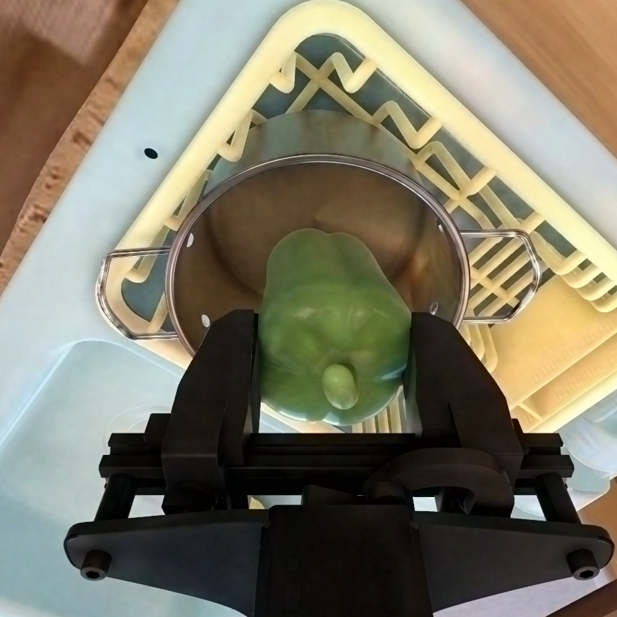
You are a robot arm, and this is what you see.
[request] What distance is the yellow dish rack near (567, 338) from the camera at (centimetres)?
[reply] It's roughly 22.4 centimetres from the lens.
[request] What distance is the green bell pepper near (309, 291) from the camera at (centimetres)?
[reply] It's roughly 14.4 centimetres from the lens.
[request] What distance is the spot at pixel (455, 315) from the camera at (centimetres)?
[reply] It's roughly 18.9 centimetres from the lens.
